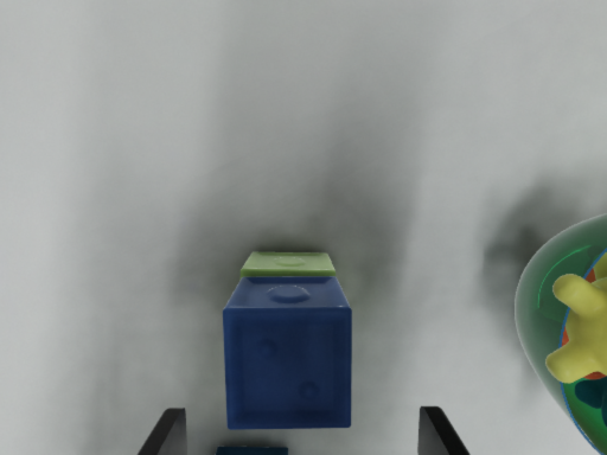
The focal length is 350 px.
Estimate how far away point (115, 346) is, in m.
0.255
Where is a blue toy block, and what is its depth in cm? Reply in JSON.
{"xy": [264, 353], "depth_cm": 14.6}
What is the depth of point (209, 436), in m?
0.265
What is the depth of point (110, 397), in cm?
26.0
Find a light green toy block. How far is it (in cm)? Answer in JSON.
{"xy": [263, 263], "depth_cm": 21.6}
